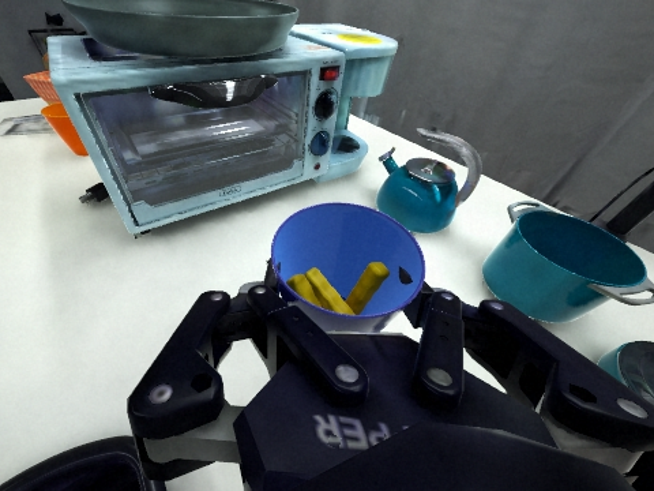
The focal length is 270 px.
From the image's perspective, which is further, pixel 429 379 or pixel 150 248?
pixel 150 248

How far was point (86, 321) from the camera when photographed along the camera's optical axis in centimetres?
24.8

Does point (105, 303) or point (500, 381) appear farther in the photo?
point (105, 303)

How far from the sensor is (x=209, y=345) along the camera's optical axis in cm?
9.1

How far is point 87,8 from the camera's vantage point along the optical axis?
0.658 feet

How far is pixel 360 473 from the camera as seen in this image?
4.1 cm

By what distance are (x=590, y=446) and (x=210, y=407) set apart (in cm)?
9.9

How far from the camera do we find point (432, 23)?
3.220 ft

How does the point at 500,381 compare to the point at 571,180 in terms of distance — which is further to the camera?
the point at 571,180

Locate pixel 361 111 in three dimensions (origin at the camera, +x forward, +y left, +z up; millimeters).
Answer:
(1338, -145, 650)

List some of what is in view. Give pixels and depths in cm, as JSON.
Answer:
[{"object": "light blue toaster oven", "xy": [179, 113], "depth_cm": 26.1}, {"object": "kettle lid", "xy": [435, 173], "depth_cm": 40.5}, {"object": "teal pot", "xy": [564, 265], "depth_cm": 39.1}, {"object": "yellow fry", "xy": [360, 296], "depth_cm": 17.5}, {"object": "teal kettle", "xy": [408, 191], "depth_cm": 40.6}]

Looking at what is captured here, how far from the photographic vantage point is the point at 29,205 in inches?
13.67

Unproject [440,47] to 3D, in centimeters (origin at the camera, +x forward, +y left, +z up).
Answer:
(97.8, -36.8, 67.4)

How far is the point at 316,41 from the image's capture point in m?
0.374

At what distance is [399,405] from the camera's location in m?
0.075

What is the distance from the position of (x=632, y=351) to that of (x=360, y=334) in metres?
0.344

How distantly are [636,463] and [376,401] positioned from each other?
0.241 ft

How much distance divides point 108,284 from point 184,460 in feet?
1.012
